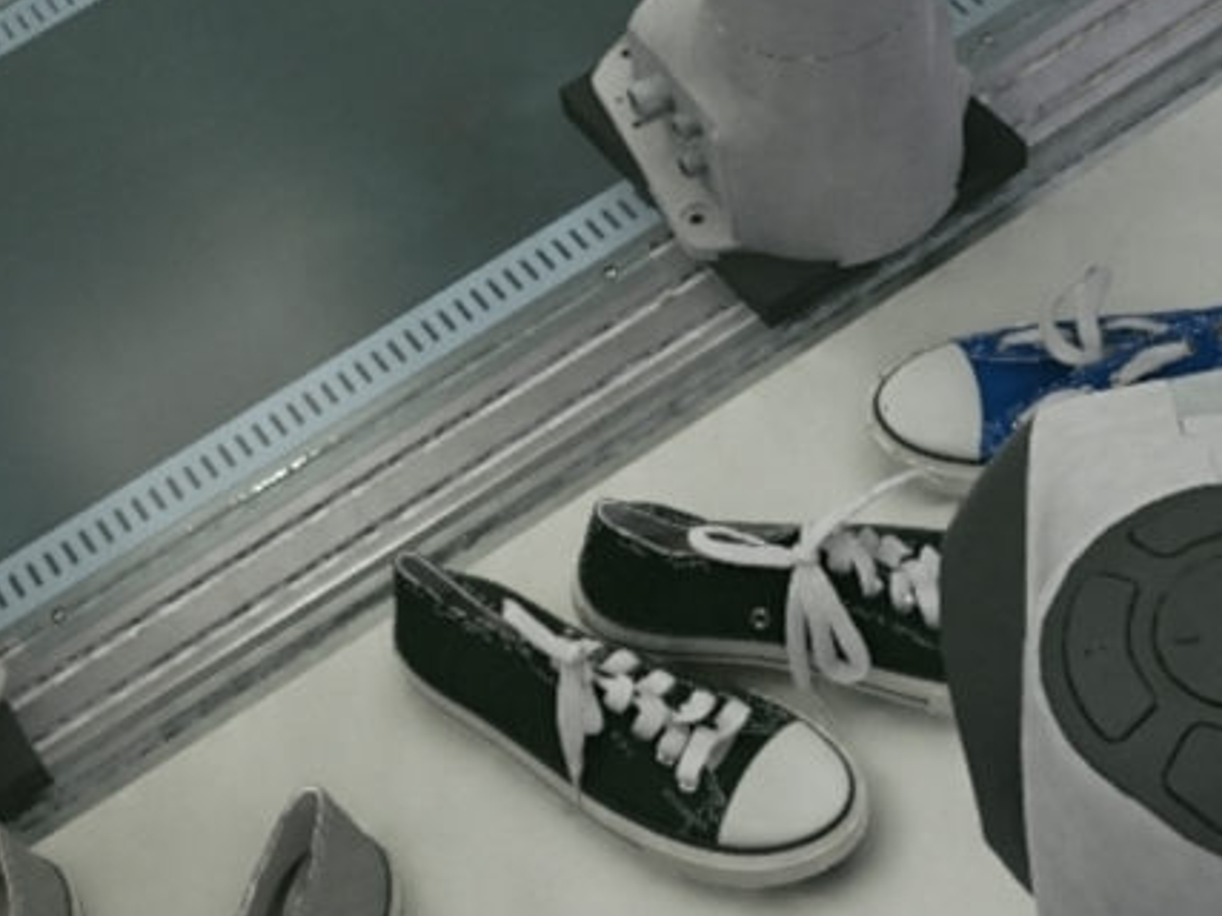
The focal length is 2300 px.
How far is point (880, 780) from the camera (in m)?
1.068
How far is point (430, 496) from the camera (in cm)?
121.7
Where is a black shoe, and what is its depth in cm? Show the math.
Pixel: (602, 731)
Edge pixels: (392, 645), (857, 841)
Apparent size = √((857 − 392)² + (841 − 645)²) = 505 px
Real size ≈ 24.5 cm
Distance = focal length × real size ÷ apparent size = 2300 × 24.5 ÷ 505 = 111.6 cm
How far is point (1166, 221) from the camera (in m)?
1.210
